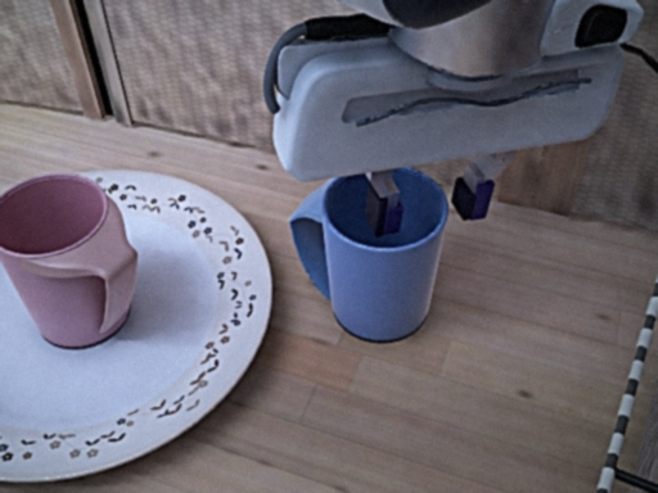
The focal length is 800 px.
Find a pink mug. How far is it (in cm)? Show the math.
Location: (45, 249)
Endpoints: (31, 178), (111, 337)
Size in pixels = sqrt((111 - 31)^2 + (337 - 178)^2) = 178 px
Physical size: about 11.9 cm
Distance = focal length * physical size / size in pixels = 800 * 11.9 / 178 = 53.5 cm
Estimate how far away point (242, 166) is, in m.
0.681
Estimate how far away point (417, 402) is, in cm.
51.8
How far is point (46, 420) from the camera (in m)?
0.504
